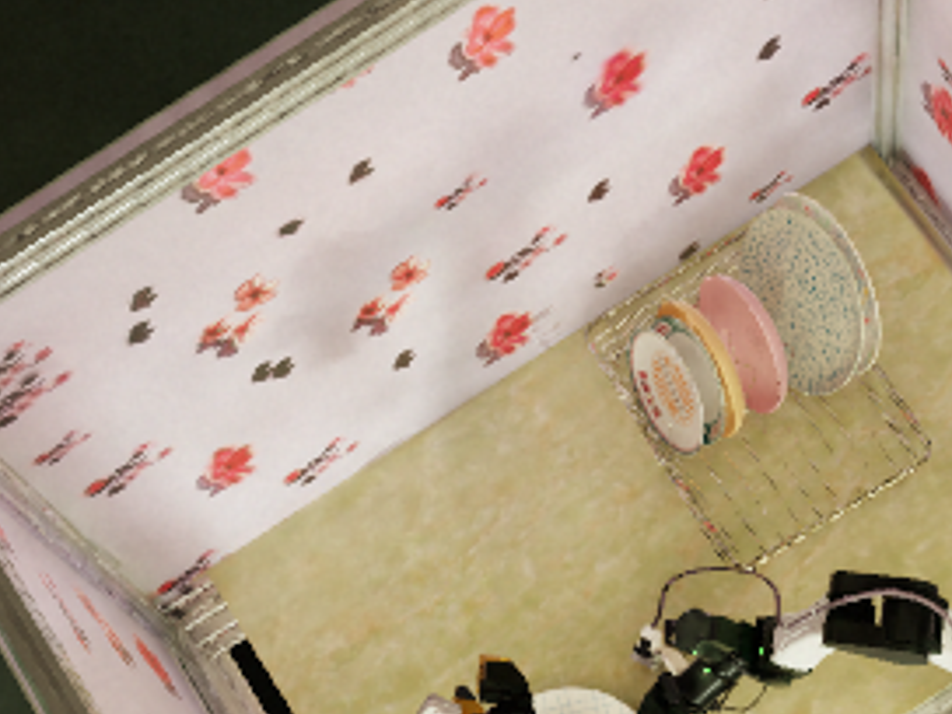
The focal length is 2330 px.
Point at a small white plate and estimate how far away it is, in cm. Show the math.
Pixel: (687, 421)
Endpoints: (645, 329), (687, 454)
Size in the image = √((687 - 645)² + (454 - 329)²) = 132 px
Physical size ≈ 17.6 cm
Depth = focal length × physical size / size in the image = 2330 × 17.6 / 132 = 310.7 cm
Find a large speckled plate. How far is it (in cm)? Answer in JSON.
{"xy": [869, 302], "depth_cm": 296.8}
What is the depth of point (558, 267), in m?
3.034
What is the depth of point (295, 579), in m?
3.183
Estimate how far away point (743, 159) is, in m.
3.065
